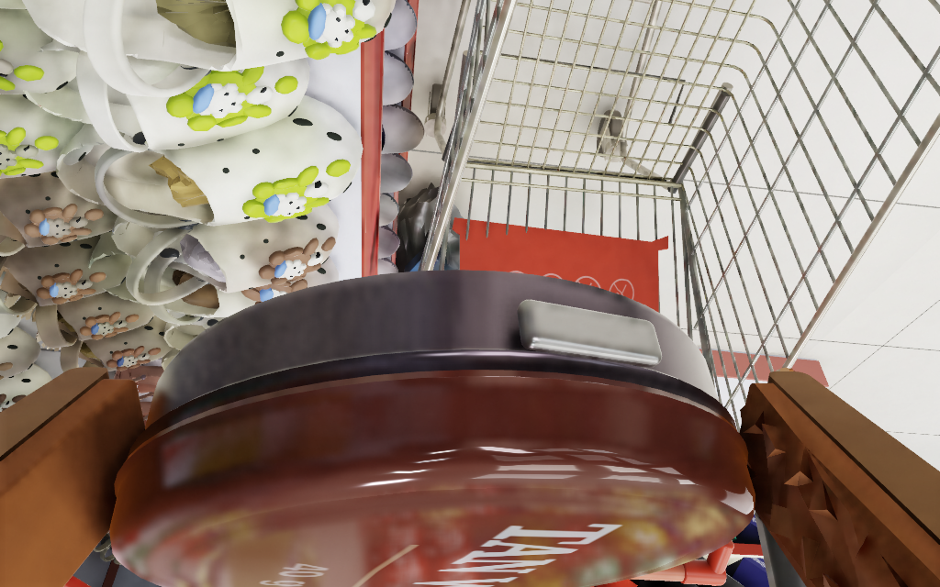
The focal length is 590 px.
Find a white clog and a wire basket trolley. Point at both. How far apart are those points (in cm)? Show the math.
White clog: pixel (264, 182), depth ≈ 42.6 cm
Wire basket trolley: pixel (623, 265), depth ≈ 78.4 cm
Offset in the image plane ≈ 35.4 cm
Depth offset = 78.4 - 42.6 = 35.8 cm
Distance = √(offset in the image plane² + depth offset²) = √(35.4² + 35.8²) = 50.3 cm
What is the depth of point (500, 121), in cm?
129.8
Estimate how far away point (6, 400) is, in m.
0.721
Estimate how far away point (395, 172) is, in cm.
90.5
